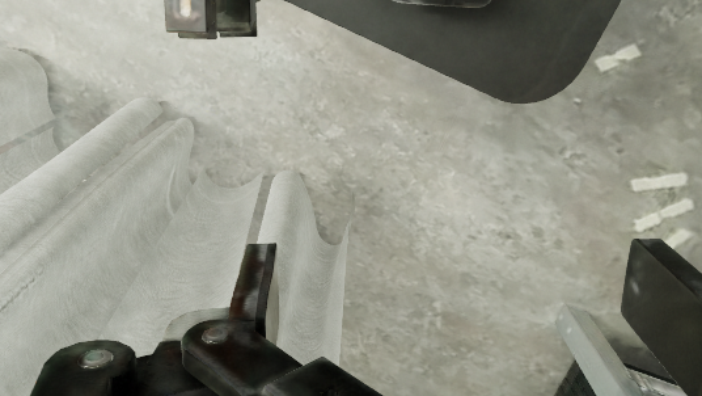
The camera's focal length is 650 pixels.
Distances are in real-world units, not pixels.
Euclidean distance the point at (x=51, y=7) to the point at (x=549, y=58): 104 centimeters
distance from camera to the point at (x=555, y=373): 138 centimeters
depth at the point at (x=583, y=87): 118 centimeters
the point at (x=51, y=7) depth: 113 centimeters
the point at (x=667, y=184) rearward offset from the point at (x=291, y=205): 22 centimeters
the point at (x=593, y=126) camera range: 120 centimeters
